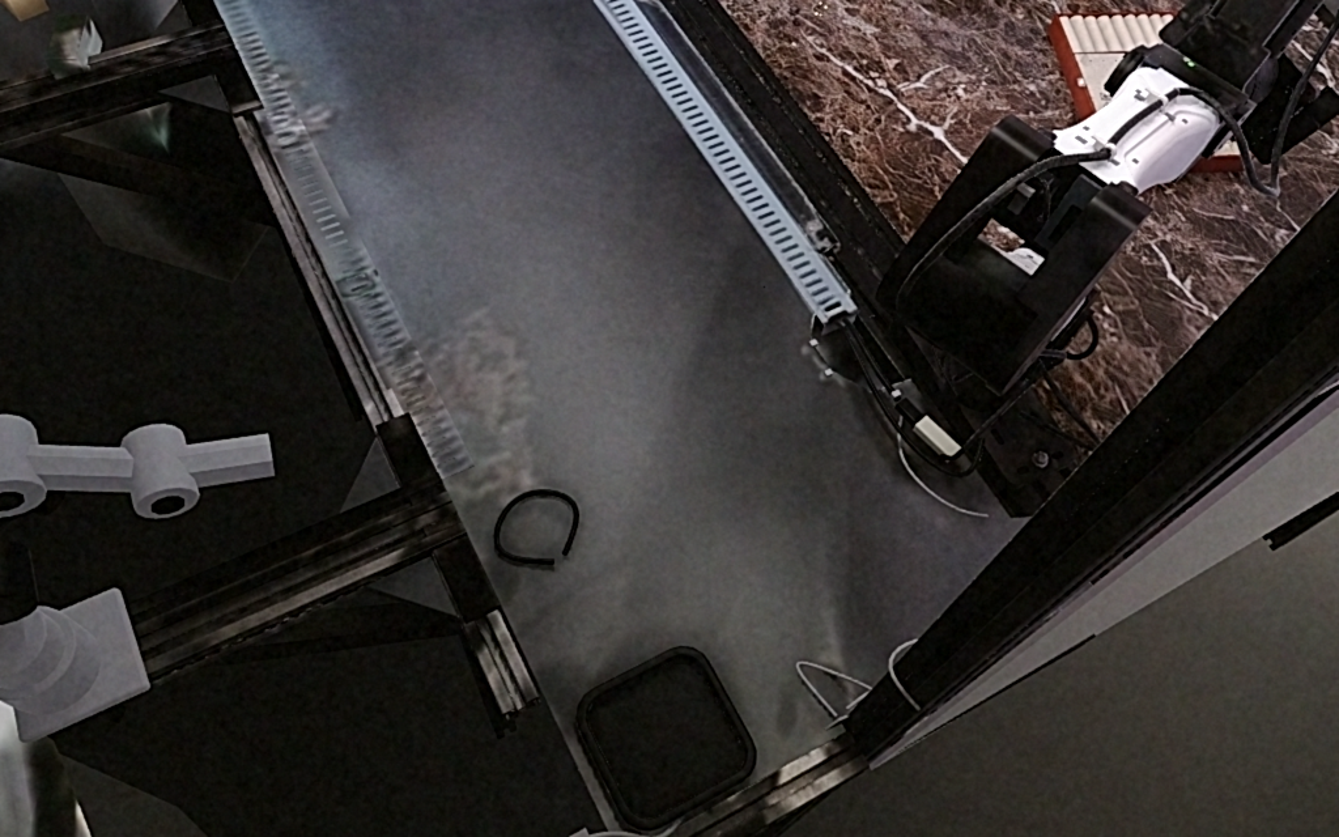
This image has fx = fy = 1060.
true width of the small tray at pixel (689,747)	0.109 metres.
